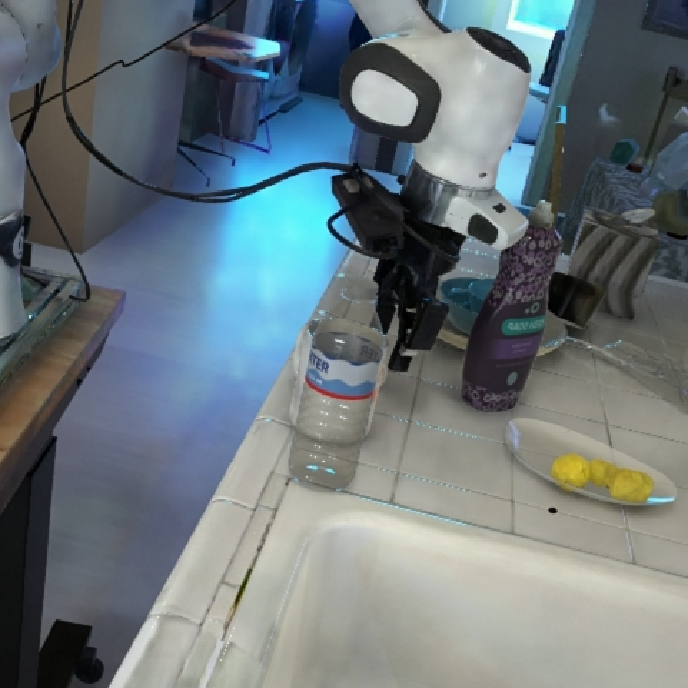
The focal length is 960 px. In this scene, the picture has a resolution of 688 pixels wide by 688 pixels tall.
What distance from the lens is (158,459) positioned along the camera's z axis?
8.377 feet

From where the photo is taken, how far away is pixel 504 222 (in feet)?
3.070

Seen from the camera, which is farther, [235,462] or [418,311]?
[418,311]

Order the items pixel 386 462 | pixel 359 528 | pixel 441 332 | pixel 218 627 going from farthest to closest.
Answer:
pixel 441 332 > pixel 386 462 > pixel 359 528 > pixel 218 627

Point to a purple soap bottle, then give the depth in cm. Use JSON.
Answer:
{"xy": [504, 333], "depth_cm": 104.0}

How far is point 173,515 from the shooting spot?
2342 mm

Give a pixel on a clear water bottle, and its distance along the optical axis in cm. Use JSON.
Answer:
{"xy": [326, 431], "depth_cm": 83.4}

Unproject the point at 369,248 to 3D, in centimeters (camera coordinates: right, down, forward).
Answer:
(2.4, -9.0, 90.0)

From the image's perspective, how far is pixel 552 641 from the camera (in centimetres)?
86.2

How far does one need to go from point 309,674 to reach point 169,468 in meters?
1.691

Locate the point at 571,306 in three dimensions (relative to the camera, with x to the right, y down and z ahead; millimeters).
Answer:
(314, -51, 1329)

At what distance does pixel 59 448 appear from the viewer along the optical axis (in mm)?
2515

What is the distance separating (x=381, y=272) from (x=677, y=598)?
460 millimetres

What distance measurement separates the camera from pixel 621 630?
84.8 cm

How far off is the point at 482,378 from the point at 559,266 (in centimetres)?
65.2

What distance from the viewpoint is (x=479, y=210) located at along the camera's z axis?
92.8 cm

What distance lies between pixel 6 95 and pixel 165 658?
27.09 inches

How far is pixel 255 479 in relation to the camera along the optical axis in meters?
0.865

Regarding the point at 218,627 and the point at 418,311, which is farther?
the point at 418,311
